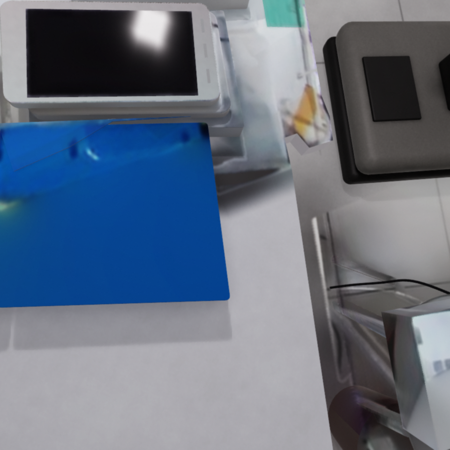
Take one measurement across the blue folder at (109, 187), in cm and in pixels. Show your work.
Real size ≈ 13.4 cm
Opposite edges: (107, 119), (113, 304)
Apparent size = √((113 − 107)² + (304 − 119)²) = 185 px
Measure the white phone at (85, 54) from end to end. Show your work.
Real size ≈ 15.5 cm
Opposite edges: (1, 54), (215, 54)
Apparent size = 215 − 1 = 214 px
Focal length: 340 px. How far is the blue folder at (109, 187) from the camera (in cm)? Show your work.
Distance = focal length × real size / apparent size = 340 × 13.4 / 185 = 24.6 cm
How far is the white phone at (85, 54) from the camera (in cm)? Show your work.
Distance = focal length × real size / apparent size = 340 × 15.5 / 214 = 24.6 cm
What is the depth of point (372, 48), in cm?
101.2
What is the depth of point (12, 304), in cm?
22.6
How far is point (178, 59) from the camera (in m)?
0.262
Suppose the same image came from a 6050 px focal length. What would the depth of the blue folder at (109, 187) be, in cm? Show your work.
Distance = focal length × real size / apparent size = 6050 × 13.4 / 185 = 438.2 cm
